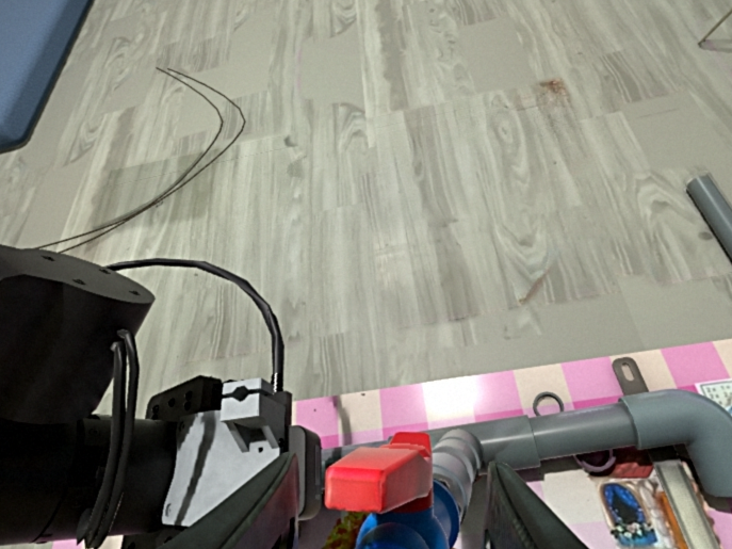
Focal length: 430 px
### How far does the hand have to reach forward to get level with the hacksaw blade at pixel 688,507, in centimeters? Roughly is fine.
The hacksaw blade at pixel 688,507 is 15cm ahead.

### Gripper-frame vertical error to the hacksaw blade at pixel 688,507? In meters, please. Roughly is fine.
Shift 0.15m down.

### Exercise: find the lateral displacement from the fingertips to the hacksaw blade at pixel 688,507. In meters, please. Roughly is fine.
Something like 0.18m right.

